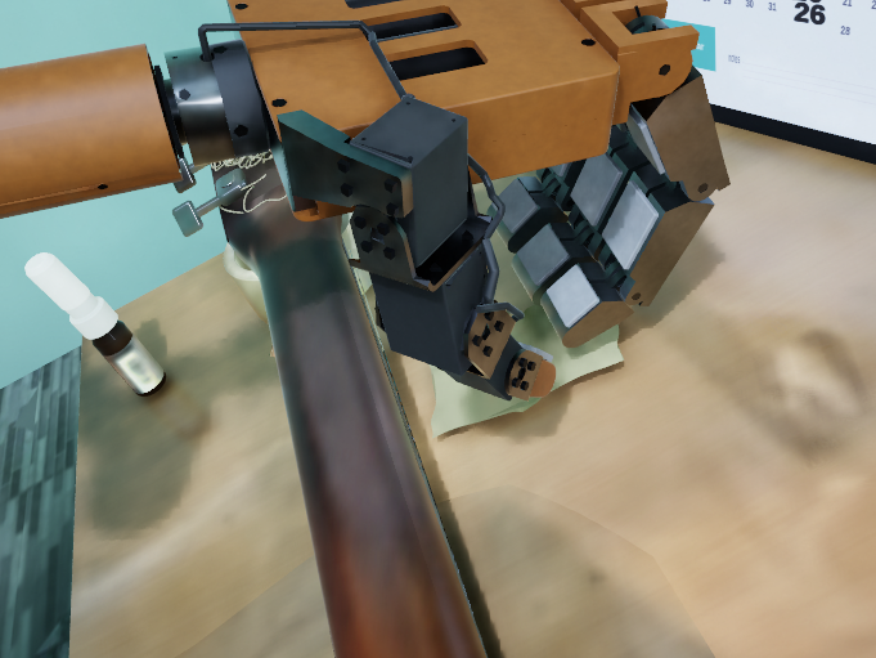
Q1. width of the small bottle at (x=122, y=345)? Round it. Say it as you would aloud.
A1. two centimetres

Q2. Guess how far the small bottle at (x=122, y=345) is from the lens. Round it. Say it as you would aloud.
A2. fifty-four centimetres

